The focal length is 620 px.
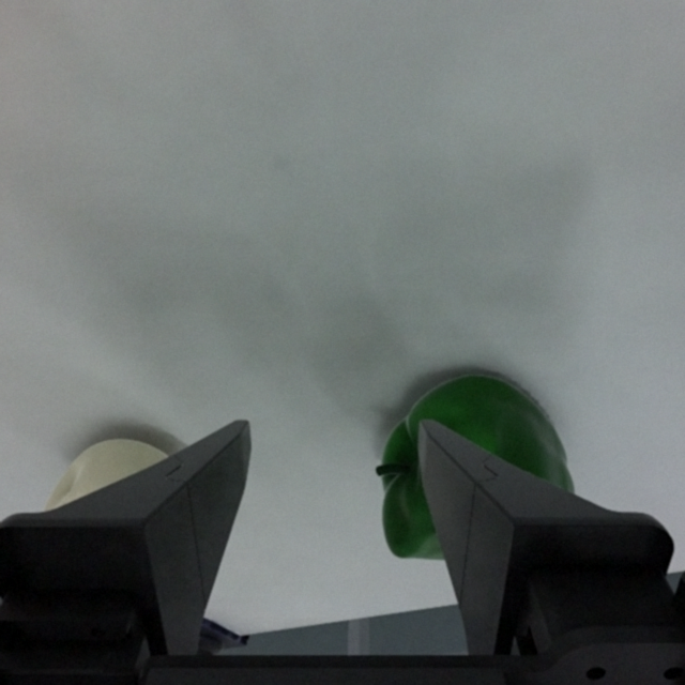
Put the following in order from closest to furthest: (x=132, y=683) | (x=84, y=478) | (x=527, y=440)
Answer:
1. (x=132, y=683)
2. (x=527, y=440)
3. (x=84, y=478)

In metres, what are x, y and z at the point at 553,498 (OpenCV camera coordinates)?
(0.040, 0.030, 0.118)

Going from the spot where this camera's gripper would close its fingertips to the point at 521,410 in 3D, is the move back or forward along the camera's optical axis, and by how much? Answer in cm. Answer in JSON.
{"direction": "forward", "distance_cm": 9.8}

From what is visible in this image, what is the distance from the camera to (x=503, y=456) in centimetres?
25.8

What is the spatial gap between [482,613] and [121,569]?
0.07 metres

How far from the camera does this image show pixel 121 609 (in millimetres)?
110

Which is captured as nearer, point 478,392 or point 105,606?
point 105,606

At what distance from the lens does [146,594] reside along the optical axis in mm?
115

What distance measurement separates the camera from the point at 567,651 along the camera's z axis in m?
0.10

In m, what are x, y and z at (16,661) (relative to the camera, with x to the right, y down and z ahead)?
(-0.056, 0.054, 0.106)

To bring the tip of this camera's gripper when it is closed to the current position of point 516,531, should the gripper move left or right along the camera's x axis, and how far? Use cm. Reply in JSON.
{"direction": "right", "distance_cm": 3.2}

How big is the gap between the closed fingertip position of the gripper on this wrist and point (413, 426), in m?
0.11

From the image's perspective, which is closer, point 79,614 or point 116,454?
point 79,614

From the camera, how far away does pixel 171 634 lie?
4.87 inches

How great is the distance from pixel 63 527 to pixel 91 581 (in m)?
0.01

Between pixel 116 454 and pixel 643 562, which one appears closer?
pixel 643 562

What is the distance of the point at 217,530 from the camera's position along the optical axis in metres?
0.15

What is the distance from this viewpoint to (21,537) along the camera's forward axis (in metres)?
0.11

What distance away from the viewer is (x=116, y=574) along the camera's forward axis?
11.2cm

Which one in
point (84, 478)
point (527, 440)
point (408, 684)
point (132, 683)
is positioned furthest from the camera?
point (84, 478)

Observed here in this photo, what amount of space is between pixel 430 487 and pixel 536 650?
0.191 ft

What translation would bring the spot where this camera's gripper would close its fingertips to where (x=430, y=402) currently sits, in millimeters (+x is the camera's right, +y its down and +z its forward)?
(41, 1, 93)

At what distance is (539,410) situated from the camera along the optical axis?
295 millimetres

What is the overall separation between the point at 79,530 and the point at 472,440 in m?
0.18

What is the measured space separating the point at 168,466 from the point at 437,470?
6.5 cm

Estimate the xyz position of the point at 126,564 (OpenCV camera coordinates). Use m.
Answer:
(-0.038, 0.040, 0.111)
